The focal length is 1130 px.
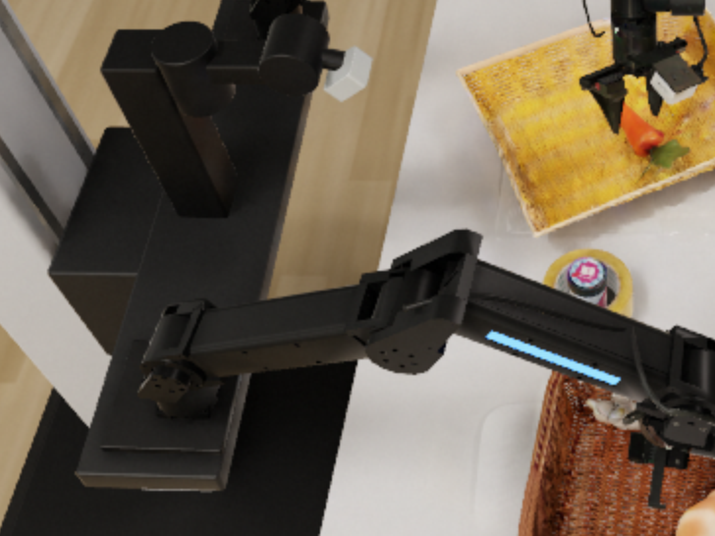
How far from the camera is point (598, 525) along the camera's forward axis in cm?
125.4

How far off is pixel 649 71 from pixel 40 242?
0.73 metres

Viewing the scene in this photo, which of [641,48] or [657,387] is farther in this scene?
[641,48]

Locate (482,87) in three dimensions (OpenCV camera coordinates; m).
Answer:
(0.176, -0.256, 1.594)

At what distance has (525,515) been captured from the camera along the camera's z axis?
1.21 metres

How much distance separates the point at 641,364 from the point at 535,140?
701mm

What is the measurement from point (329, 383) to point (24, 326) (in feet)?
1.95

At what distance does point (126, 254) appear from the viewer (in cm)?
136.4

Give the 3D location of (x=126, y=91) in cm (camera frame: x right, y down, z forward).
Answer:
(-22.6, -18.1, 119.9)

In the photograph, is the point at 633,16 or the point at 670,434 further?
the point at 633,16

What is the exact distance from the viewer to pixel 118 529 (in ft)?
6.34

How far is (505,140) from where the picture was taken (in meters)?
1.58

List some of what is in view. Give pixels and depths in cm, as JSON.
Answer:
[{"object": "croissant", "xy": [702, 531], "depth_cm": 118.4}]

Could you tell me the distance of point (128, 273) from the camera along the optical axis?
135.0cm

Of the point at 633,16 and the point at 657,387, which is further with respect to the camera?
the point at 633,16

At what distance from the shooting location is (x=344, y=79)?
1.13m

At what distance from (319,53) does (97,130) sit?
1756 mm

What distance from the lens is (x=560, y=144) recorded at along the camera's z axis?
155.6cm
